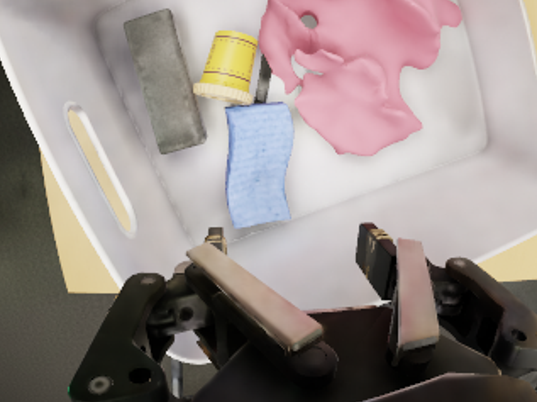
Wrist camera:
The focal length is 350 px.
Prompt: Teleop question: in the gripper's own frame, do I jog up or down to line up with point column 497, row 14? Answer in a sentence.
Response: In the gripper's frame, pointing straight at point column 497, row 14 requires the gripper to move up.

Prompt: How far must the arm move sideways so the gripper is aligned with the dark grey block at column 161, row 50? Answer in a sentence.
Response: The arm's lateral step to align the jaws with the dark grey block is 84 mm left.

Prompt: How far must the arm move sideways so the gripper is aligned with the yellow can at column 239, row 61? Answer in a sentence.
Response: The arm's lateral step to align the jaws with the yellow can at column 239, row 61 is 21 mm left.

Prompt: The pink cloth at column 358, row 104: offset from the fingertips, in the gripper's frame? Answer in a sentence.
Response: The hand-frame displacement from the fingertips to the pink cloth at column 358, row 104 is 85 mm right, 62 mm up and 148 mm forward.

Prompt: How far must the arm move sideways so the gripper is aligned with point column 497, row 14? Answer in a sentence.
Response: The arm's lateral step to align the jaws with point column 497, row 14 is 217 mm right.

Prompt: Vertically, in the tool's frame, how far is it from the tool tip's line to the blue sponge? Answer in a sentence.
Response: On the wrist cam picture, the blue sponge is away from where the fingers aim, vertically, by 4 mm up.

